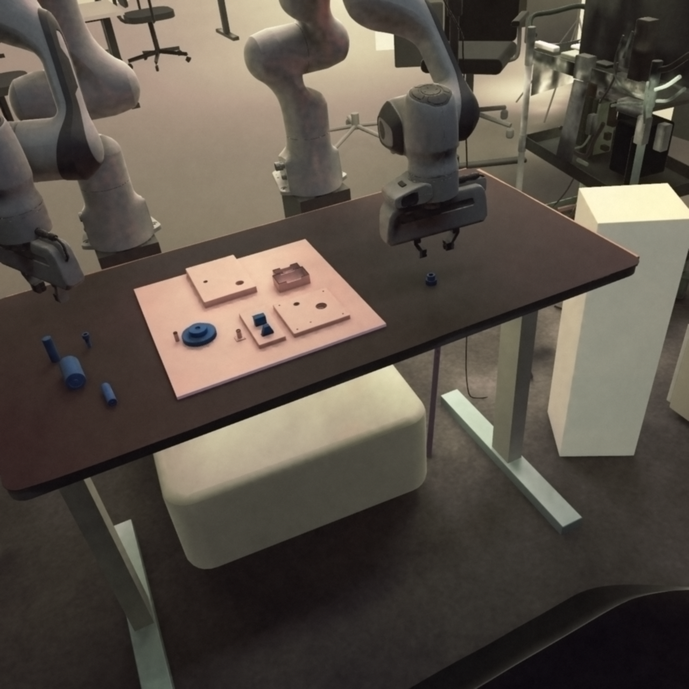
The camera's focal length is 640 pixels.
The depth of the spot at pixel x=18, y=616 exceeds that of the blue large cylinder located at x=70, y=373 by 2.1 feet.
The estimated depth of the light stand located at x=453, y=7 from the camera is 4.9 feet.
Weighing the spot at pixel x=431, y=86 against the spot at pixel x=652, y=129 for camera distance, the nearer is the spot at pixel x=431, y=86.
Of the spot at pixel x=505, y=264 and the spot at pixel x=683, y=593, the lower depth value goes to the spot at pixel x=505, y=264.
Between the blue large cylinder located at x=70, y=373 and the light stand located at x=453, y=7, the distance is 3.9 feet.
The spot at pixel x=295, y=232 lies at roughly 4.9 feet from the camera.
